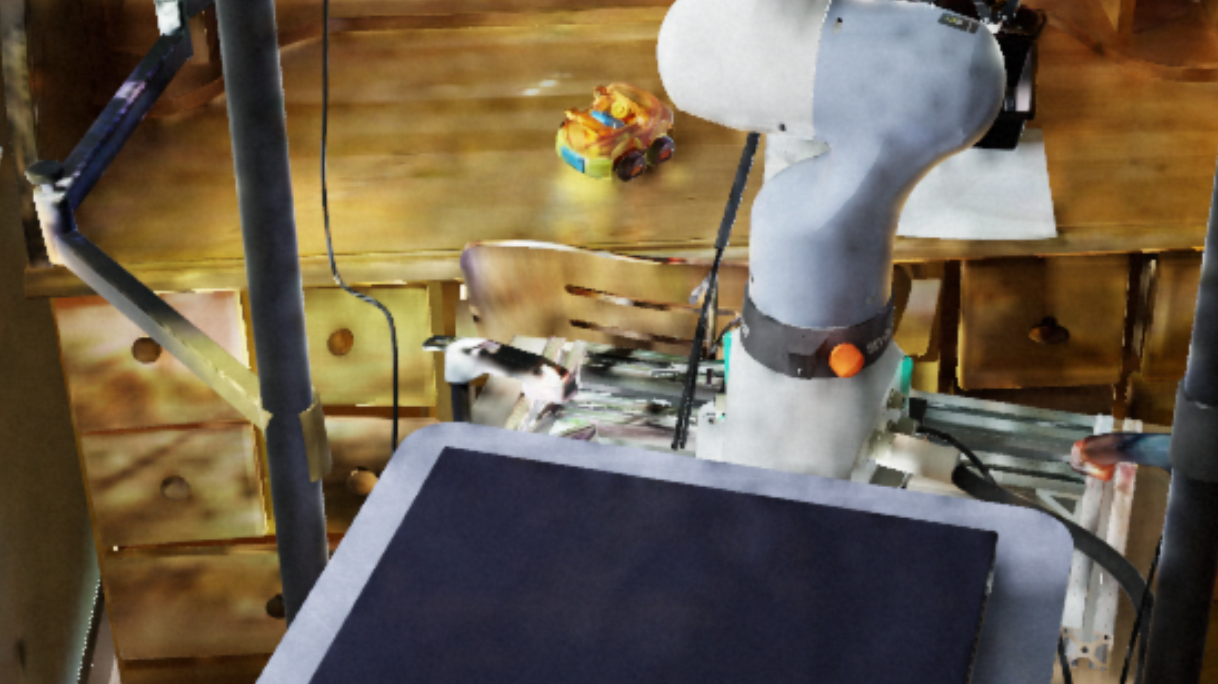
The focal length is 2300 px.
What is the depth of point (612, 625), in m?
1.333
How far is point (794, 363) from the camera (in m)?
1.728
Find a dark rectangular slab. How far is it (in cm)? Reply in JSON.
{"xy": [636, 645], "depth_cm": 131.8}
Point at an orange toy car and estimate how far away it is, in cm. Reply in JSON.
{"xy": [610, 123], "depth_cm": 225.2}
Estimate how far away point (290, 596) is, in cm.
162.9
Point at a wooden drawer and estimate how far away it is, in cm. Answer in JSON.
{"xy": [196, 487], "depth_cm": 228.3}
